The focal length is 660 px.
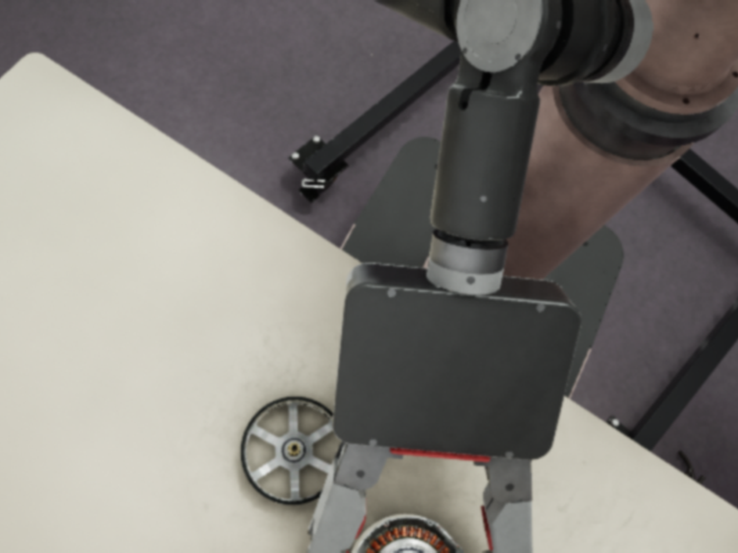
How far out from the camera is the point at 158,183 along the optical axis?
620 millimetres

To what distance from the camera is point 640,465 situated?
23.04 inches

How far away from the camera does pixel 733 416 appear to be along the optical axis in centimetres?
145.4

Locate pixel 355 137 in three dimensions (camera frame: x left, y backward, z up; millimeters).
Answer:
(29, -1407, 297)

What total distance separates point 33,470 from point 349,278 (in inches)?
12.52

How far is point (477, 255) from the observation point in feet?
1.249

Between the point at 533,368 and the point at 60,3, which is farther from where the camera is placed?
the point at 60,3

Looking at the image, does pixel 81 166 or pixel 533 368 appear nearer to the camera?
pixel 533 368

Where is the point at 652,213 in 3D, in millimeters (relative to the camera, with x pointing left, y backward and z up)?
(-689, -1601, 153)

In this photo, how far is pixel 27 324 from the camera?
0.563 m

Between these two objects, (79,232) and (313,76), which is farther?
(313,76)

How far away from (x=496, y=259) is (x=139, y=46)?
57.46 inches

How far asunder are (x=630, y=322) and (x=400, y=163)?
660 mm

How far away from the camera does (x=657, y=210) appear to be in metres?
1.605

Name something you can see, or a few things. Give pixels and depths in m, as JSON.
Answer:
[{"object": "silver spoked rotor", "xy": [279, 462], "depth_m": 0.544}]

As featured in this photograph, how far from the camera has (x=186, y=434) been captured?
0.549 metres

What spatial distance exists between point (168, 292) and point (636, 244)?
1.279 meters

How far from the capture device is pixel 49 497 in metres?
0.521
